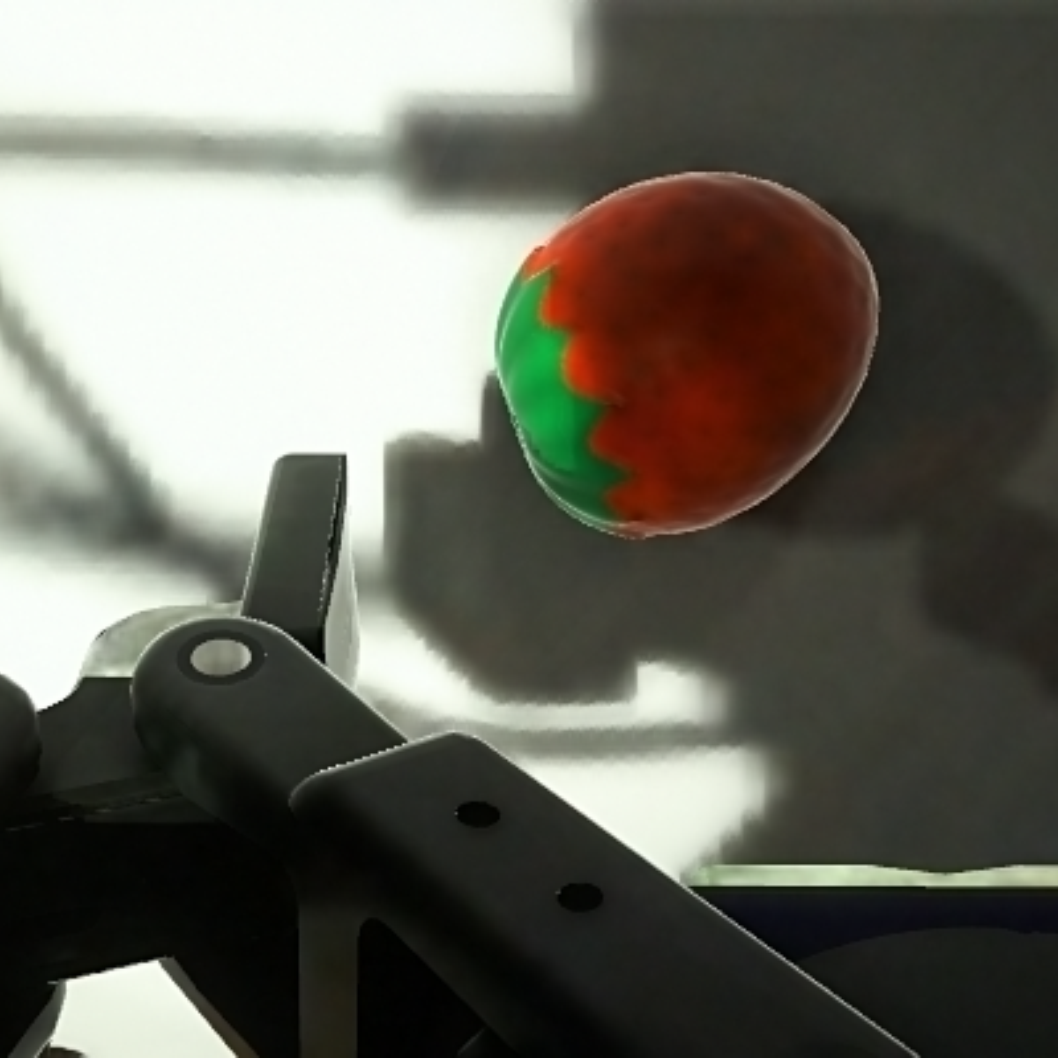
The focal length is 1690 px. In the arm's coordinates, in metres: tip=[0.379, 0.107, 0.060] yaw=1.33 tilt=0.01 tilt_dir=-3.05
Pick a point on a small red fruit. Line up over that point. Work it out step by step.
Small red fruit: pixel (702, 347)
Where the gripper would land: (698, 404)
Error right in the picture ~ 0.001 m
Error up in the picture ~ 0.006 m
Picture right, in the arm's axes = (cos(yaw), sin(yaw)) = (cos(1.33), sin(1.33)) = (0.238, 0.971)
Picture up, in the arm's axes = (-sin(yaw), cos(yaw)) = (-0.971, 0.238)
Move = error right * picture right + error up * picture up = 0.001 * (0.238, 0.971) + 0.006 * (-0.971, 0.238) = (-0.006, 0.002) m
Goal = tip + move = (0.379, 0.107) + (-0.006, 0.002) = (0.373, 0.109) m
Distance to move = sqrt((-0.006)**2 + 0.002**2) = 0.006 m
Already lined up (within 0.02 m)? 0.006 < 0.02, so yes
